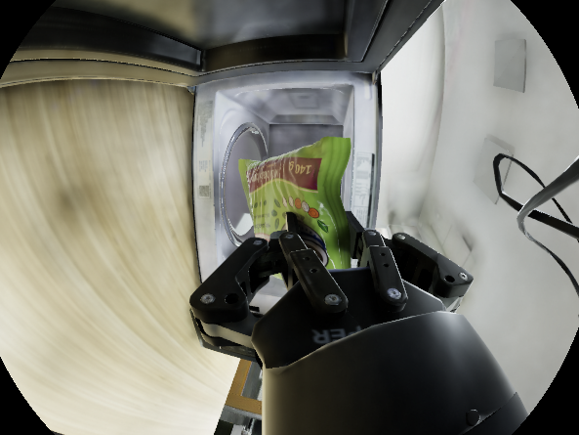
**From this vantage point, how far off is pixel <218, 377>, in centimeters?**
roughly 39.2 centimeters

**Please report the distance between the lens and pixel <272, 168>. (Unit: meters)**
roughly 0.186 meters

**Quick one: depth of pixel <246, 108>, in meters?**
roughly 0.333 meters

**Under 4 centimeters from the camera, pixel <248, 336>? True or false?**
false

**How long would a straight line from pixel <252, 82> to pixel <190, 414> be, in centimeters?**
roughly 57.1 centimeters

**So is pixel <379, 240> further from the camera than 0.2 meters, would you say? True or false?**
false

